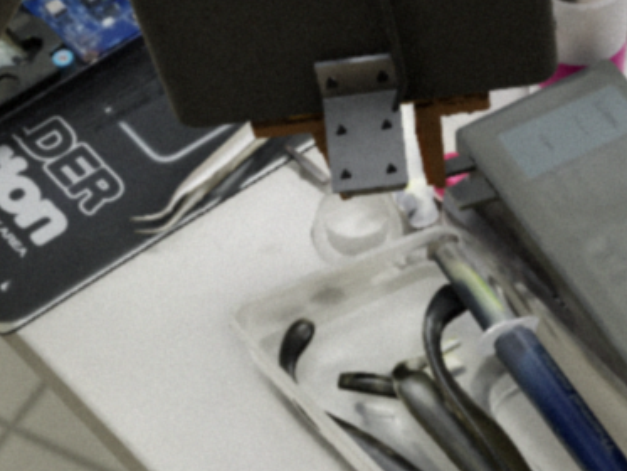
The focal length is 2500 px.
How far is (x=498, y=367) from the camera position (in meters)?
0.980

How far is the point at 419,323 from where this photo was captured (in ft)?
3.264

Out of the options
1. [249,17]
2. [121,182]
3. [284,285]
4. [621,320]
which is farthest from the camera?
[121,182]

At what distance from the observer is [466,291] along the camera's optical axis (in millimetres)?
977

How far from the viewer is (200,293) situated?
1.013 m

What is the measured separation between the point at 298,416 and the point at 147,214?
119mm

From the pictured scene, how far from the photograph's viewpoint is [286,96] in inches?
34.76

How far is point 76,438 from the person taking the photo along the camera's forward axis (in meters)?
1.977

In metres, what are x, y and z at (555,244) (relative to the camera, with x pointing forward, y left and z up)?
(0.945, -0.092, -0.004)

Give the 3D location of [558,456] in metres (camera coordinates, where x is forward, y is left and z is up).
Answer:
(0.953, -0.094, -0.085)

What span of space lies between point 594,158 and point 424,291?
3.55 inches

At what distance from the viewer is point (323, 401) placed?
97.5 centimetres

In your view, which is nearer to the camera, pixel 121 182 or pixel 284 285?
pixel 284 285

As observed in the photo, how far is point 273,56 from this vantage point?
2.835 ft

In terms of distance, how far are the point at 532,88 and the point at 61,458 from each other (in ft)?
3.252

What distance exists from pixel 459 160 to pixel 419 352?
0.255 feet

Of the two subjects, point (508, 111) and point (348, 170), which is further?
point (508, 111)
